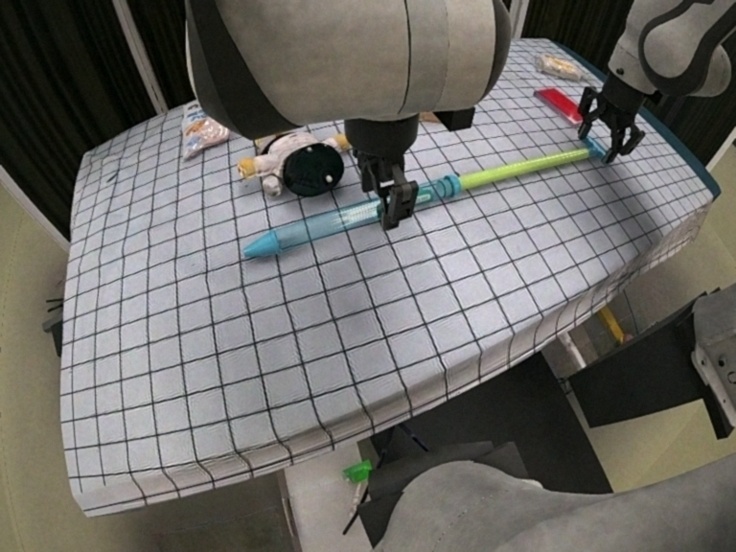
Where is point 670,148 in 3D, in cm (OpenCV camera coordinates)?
(76.4, -32.3, 59.2)

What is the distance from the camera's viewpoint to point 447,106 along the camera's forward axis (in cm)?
17.5

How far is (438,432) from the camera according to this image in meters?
0.83

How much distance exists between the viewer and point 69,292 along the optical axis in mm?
406

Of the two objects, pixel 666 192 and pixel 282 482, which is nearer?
pixel 666 192

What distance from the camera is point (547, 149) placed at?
0.54 meters

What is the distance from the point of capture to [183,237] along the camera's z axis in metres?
0.45

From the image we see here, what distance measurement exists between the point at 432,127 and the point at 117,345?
600 millimetres

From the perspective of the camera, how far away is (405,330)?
386 mm

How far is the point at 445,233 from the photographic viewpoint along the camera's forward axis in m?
0.45

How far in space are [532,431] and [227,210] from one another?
917 mm

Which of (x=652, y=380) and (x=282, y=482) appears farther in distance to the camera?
(x=282, y=482)

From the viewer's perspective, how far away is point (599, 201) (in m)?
0.49

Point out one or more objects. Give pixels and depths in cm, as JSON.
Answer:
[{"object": "yellow bar", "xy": [613, 332], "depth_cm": 106.6}]

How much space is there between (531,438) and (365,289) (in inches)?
29.35

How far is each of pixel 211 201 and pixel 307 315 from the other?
0.25 meters

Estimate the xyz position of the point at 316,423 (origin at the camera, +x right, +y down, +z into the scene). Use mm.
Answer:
(-53, 153, 336)

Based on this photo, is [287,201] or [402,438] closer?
[287,201]
